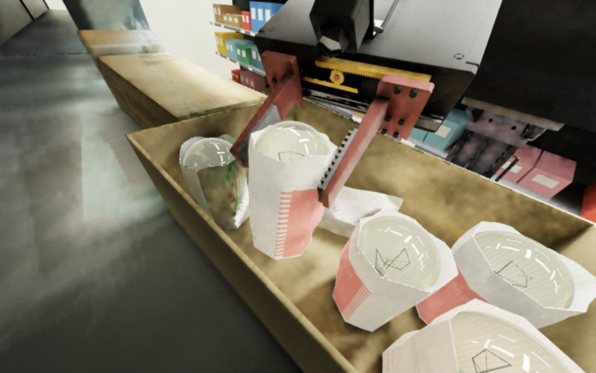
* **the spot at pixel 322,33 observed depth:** 0.096 m
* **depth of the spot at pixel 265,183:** 0.100 m
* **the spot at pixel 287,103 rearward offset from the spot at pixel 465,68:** 0.044 m
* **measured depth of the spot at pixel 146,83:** 0.253 m
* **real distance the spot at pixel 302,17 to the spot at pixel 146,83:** 0.230 m
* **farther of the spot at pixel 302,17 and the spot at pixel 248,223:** the spot at pixel 248,223
